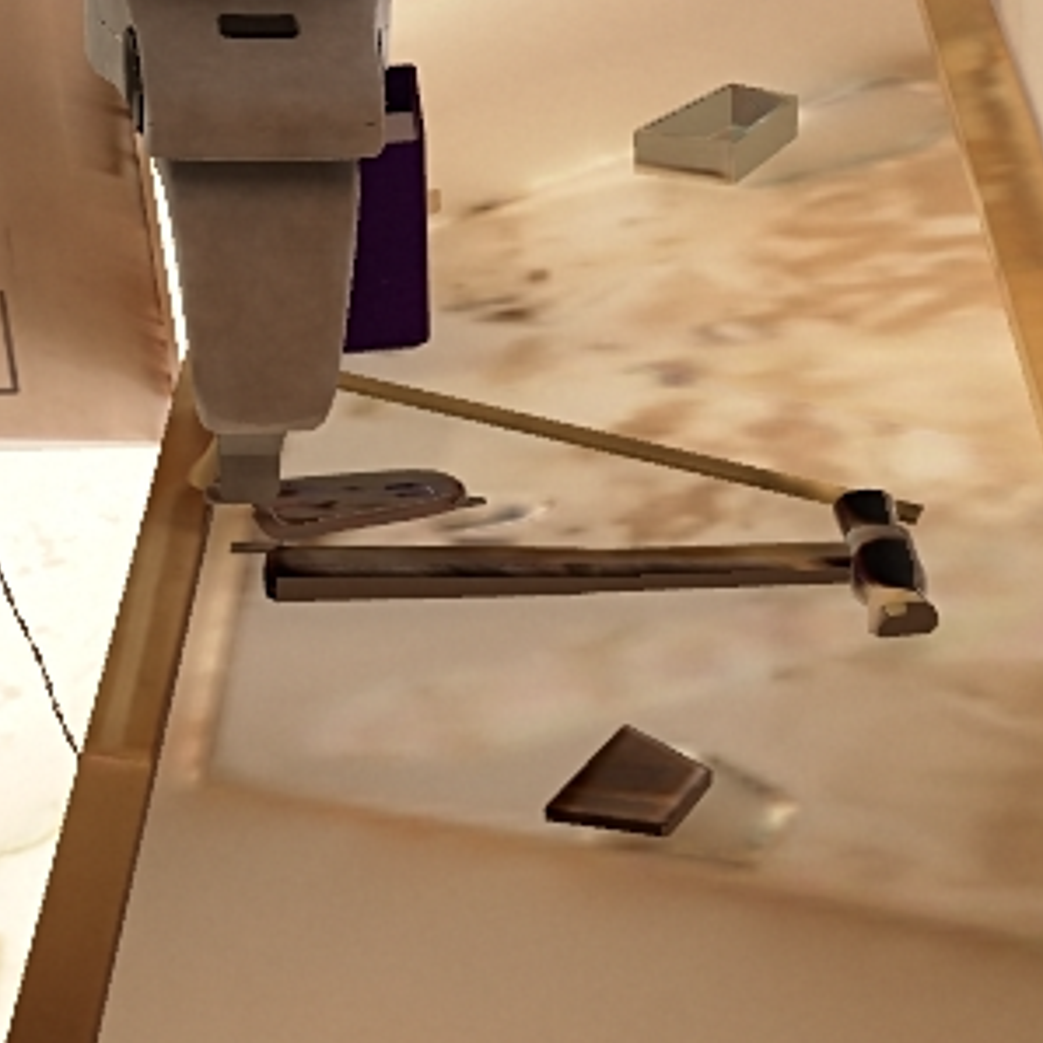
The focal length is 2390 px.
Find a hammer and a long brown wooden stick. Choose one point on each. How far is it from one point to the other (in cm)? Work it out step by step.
Hammer: pixel (869, 537), depth ≈ 87.1 cm
Long brown wooden stick: pixel (449, 404), depth ≈ 97.2 cm
Difference across the image ≈ 16.7 cm
Depth difference = 97.2 − 87.1 = 10.1 cm
Distance = √(difference across the image² + depth difference²) = √(16.7² + 10.1²) = 19.5 cm
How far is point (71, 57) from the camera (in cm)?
104.4
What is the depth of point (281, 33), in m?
0.639
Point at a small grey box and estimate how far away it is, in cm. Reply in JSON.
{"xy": [743, 134], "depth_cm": 112.4}
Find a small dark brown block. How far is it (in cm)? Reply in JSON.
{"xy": [628, 796], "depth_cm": 77.2}
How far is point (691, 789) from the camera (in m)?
0.774
